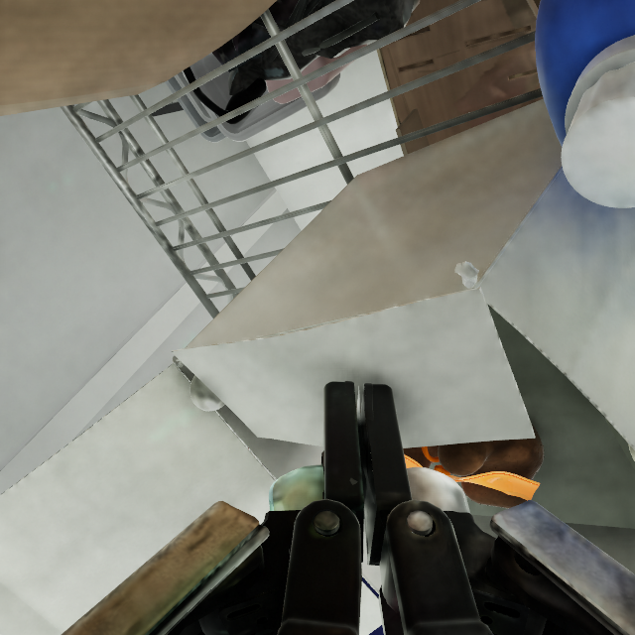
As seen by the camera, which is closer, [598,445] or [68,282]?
[598,445]

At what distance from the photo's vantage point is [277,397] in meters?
0.174

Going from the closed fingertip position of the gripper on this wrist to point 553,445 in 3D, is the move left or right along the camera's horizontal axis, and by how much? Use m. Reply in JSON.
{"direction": "right", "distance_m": 0.066}

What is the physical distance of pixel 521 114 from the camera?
21.4cm

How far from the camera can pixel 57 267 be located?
923 millimetres

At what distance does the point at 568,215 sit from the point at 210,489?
154 millimetres

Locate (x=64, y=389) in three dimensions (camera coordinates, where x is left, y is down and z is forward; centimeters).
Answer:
(39.4, 11.2, 91.0)

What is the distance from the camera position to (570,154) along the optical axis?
0.099m

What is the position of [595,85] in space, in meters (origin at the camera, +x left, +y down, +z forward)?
(-0.049, -0.040, 0.102)

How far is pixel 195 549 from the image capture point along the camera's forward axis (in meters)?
0.096

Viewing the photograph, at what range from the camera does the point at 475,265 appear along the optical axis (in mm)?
124

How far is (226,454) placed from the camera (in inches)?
8.46

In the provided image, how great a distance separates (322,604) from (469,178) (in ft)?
0.443

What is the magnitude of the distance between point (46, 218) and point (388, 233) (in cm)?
87.6

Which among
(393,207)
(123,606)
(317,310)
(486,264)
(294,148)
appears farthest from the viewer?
(294,148)

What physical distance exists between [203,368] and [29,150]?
2.879ft

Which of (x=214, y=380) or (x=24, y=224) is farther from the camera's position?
(x=24, y=224)

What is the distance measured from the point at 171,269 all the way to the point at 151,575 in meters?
1.029

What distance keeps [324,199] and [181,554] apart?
1.214 meters

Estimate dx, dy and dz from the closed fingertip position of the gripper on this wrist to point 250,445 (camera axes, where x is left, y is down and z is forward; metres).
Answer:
(0.035, 0.023, 0.065)

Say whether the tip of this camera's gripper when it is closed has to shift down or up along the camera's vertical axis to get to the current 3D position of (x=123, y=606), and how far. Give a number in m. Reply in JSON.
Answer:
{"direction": "down", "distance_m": 0.019}

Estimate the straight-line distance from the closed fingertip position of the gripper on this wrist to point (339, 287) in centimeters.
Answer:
3.5

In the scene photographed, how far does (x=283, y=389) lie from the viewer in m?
0.169

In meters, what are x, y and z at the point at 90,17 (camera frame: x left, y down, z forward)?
(0.072, -0.095, 0.184)

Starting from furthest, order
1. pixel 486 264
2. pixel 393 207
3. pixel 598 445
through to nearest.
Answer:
pixel 393 207
pixel 598 445
pixel 486 264

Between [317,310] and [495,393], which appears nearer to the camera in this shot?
[495,393]

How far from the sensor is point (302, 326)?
152 millimetres
